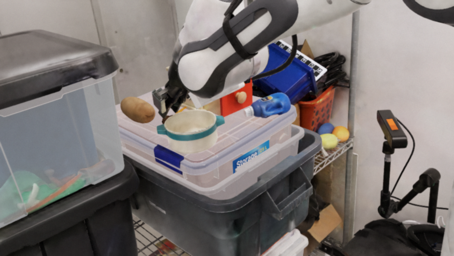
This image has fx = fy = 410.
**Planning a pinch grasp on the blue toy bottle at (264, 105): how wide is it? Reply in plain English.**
About 5 cm across.

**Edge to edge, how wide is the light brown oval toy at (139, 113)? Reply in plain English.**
Around 6 cm across.

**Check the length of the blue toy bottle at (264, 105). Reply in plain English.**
Probably 13 cm.

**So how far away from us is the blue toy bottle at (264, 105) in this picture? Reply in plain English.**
Maybe 107 cm.

